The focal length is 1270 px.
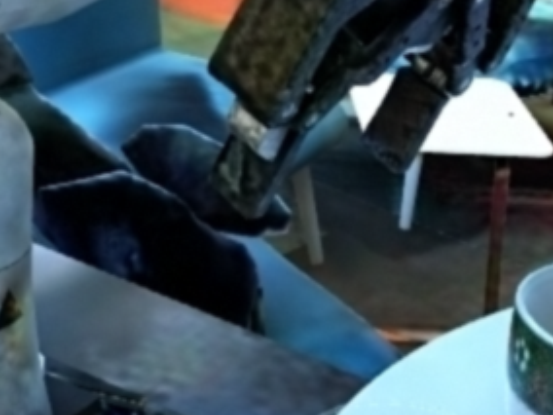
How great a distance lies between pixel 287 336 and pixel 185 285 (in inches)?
10.18

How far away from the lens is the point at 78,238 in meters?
1.787

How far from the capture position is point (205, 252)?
1.786 meters

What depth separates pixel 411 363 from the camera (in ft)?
2.550

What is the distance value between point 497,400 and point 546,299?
0.073m

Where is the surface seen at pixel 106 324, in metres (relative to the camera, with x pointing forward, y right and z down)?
(1.114, -0.145, 0.100)

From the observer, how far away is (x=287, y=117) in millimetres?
377

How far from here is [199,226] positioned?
1.819 metres

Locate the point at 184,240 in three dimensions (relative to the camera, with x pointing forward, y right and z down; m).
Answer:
(1.798, -0.128, 0.046)

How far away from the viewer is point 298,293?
2.118m

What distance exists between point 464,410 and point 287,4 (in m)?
0.426

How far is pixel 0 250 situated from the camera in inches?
31.90

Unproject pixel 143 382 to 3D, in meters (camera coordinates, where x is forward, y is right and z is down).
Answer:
(1.038, -0.106, 0.140)

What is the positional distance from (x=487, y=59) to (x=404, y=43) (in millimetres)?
89

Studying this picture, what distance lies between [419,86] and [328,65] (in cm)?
8.7

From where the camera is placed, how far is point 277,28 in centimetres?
36.4

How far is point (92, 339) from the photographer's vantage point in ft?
3.574
